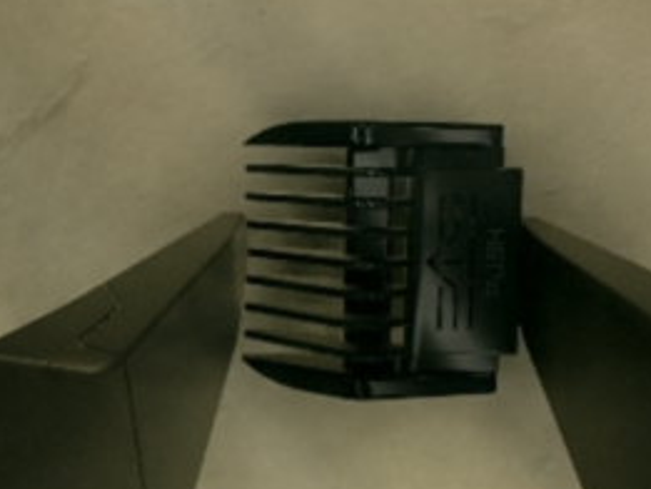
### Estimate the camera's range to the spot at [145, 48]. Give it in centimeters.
12.9 centimeters

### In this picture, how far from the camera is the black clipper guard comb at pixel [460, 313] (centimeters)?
10.6 centimeters

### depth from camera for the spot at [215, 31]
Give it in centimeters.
12.9 centimeters

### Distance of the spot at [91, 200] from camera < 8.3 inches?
yes

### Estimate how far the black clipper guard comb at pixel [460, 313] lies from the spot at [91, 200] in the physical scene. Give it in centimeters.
8.1 centimeters

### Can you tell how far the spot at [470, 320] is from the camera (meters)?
0.106 meters

